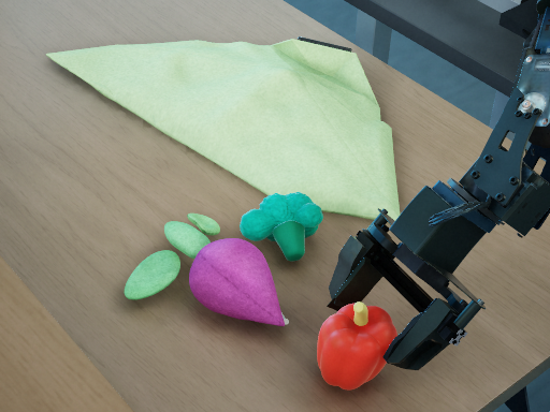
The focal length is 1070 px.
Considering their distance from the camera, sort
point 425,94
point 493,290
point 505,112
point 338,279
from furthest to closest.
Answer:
point 425,94, point 493,290, point 338,279, point 505,112

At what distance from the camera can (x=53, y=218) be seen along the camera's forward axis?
801 mm

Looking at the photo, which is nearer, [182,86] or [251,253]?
[251,253]

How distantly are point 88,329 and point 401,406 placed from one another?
21.3 cm

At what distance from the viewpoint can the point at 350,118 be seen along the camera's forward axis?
88.0cm

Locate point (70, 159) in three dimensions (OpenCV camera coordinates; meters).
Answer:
(-0.163, -0.037, 0.855)

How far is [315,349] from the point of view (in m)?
0.712

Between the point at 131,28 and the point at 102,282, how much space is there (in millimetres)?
338

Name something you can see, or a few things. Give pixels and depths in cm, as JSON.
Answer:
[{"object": "yellow green cloth", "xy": [280, 114], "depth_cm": 86.6}, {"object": "purple plush turnip", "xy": [215, 283], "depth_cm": 70.5}, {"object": "red bell pepper toy", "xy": [358, 326], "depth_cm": 66.2}, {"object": "green broccoli toy", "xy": [278, 210], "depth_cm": 76.8}]

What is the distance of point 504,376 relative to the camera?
27.56 inches

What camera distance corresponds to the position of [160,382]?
0.686 metres

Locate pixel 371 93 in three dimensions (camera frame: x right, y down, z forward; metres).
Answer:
(0.083, -0.096, 0.921)

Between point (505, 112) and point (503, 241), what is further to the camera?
point (503, 241)

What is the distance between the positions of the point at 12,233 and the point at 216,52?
25.9cm

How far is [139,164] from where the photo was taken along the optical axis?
85.3cm

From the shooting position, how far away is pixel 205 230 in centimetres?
76.1

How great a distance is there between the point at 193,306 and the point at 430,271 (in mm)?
175

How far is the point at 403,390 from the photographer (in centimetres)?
68.8
